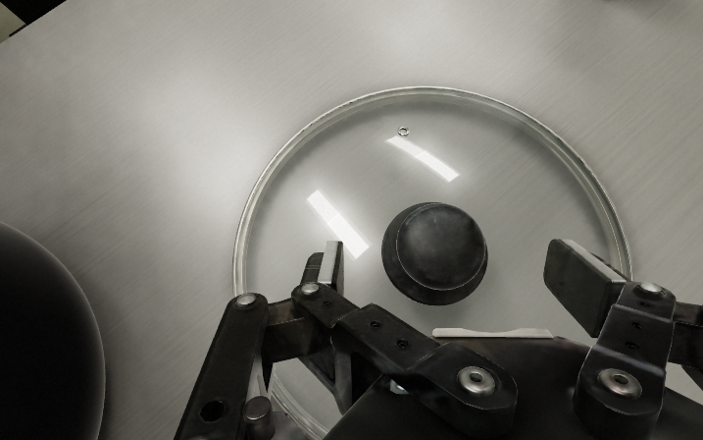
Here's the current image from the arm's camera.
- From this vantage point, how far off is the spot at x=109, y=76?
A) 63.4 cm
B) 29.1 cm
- B
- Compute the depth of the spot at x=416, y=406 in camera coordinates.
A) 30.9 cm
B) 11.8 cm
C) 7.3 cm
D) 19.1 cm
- C
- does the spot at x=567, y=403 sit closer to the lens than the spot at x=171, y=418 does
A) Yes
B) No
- A
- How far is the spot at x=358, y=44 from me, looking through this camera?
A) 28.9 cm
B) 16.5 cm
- A
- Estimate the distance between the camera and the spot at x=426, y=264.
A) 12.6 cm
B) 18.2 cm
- B
